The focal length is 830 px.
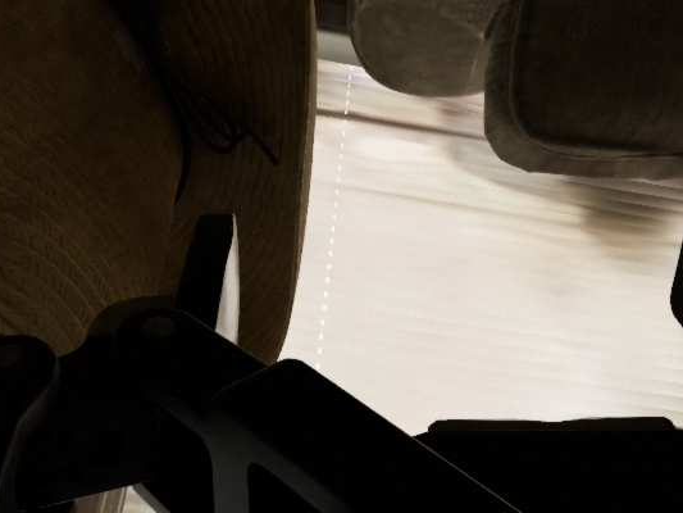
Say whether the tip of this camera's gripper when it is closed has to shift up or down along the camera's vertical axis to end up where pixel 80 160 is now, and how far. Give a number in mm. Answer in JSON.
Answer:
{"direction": "up", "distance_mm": 20}

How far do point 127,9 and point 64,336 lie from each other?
0.344ft

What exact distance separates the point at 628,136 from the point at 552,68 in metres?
0.098

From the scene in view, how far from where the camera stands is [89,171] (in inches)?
9.11

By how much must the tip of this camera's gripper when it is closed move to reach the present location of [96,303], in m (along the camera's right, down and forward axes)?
(-0.092, 0.019, 0.068)

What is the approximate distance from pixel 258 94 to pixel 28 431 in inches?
8.35

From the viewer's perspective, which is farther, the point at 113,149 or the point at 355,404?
the point at 113,149

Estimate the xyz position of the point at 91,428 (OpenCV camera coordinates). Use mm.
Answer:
(-32, 22, 108)

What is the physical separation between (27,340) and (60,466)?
1.7cm

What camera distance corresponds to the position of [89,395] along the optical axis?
4.21 inches

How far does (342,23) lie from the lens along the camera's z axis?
1253mm

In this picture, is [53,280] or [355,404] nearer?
[355,404]

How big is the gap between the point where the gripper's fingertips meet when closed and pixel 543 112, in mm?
653

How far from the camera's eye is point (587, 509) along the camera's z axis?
8.6 centimetres

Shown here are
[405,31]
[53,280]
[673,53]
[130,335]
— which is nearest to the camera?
[130,335]

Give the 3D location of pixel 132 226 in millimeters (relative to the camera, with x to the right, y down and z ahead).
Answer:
(-63, -9, 253)

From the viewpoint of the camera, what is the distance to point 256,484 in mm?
94

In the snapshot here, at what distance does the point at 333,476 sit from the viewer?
0.081 metres

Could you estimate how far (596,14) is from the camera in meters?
0.770

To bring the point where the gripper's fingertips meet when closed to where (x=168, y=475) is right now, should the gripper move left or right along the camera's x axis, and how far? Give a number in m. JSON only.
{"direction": "left", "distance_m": 0.046}

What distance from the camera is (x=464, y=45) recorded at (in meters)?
0.929

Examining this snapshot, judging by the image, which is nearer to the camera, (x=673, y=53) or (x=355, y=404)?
(x=355, y=404)

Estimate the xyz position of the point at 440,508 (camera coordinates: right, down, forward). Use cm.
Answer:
(0.9, 2.3, 7.7)

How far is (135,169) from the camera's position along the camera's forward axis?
0.838 ft

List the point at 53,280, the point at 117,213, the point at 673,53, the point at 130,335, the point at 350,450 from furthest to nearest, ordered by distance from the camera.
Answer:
1. the point at 673,53
2. the point at 117,213
3. the point at 53,280
4. the point at 130,335
5. the point at 350,450

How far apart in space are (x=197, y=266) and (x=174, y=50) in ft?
0.559
